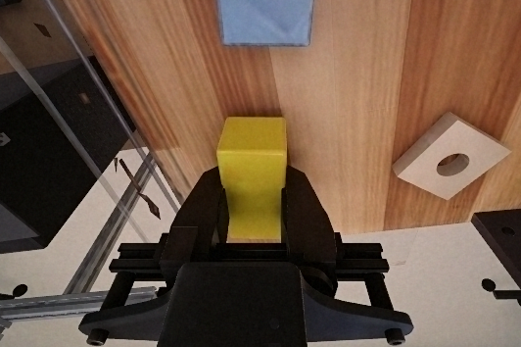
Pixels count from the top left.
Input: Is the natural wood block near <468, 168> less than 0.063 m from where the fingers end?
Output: no
